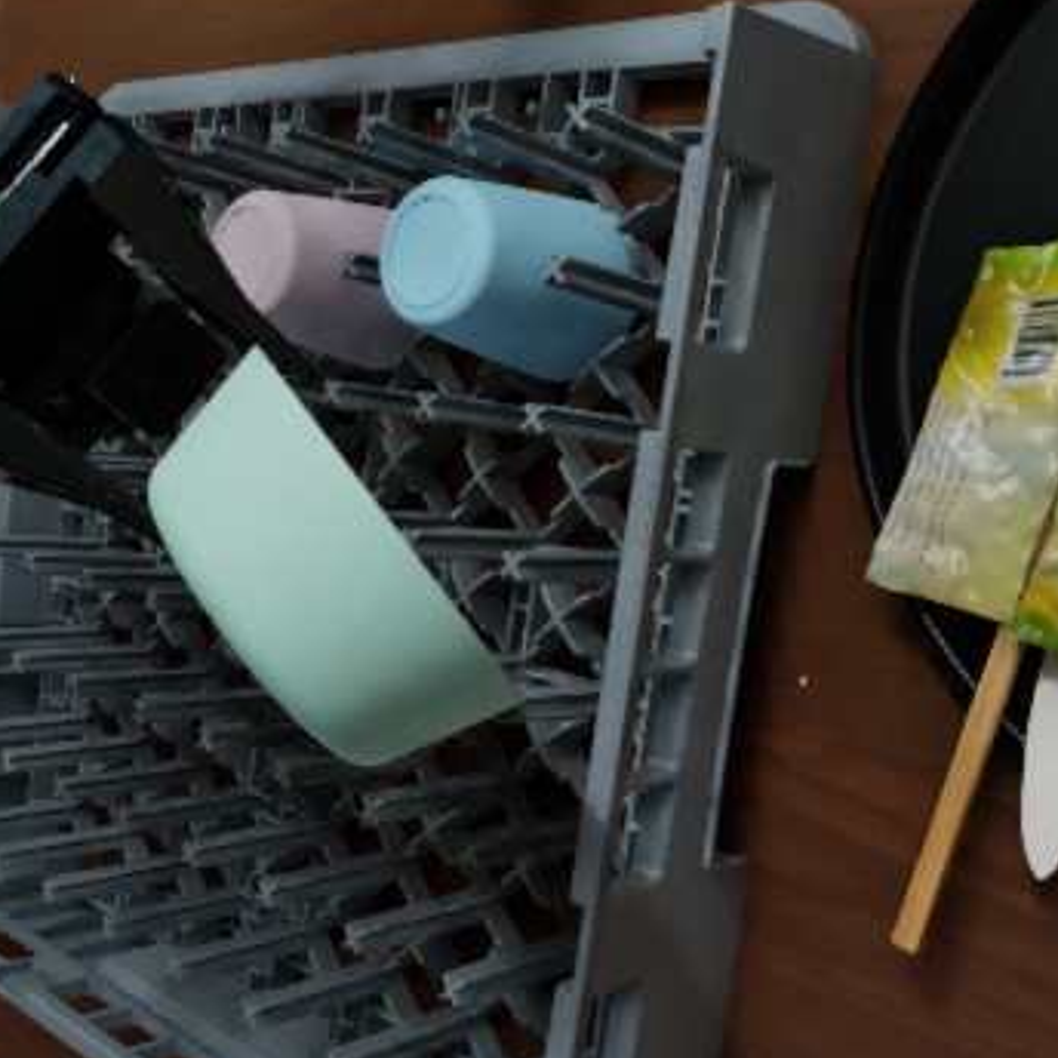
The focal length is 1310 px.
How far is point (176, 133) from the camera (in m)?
0.77
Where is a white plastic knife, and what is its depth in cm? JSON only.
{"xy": [1050, 813], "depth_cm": 41.2}
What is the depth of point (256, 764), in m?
0.67
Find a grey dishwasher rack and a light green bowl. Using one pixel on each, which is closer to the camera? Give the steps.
Grey dishwasher rack: pixel (87, 927), depth ≈ 74.7 cm
Light green bowl: pixel (376, 665), depth ≈ 30.6 cm
Compare the depths: 30.6 < 74.7
Closer: light green bowl
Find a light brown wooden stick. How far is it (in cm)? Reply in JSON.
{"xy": [1007, 659], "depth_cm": 42.1}
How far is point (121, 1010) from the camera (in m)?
0.65
